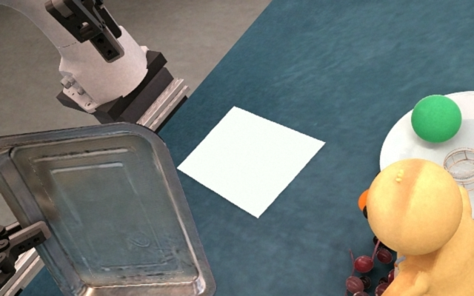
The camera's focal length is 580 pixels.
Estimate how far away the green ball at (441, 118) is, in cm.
69.6
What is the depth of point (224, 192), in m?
0.864
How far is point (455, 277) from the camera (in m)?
0.525
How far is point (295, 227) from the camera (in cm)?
76.4
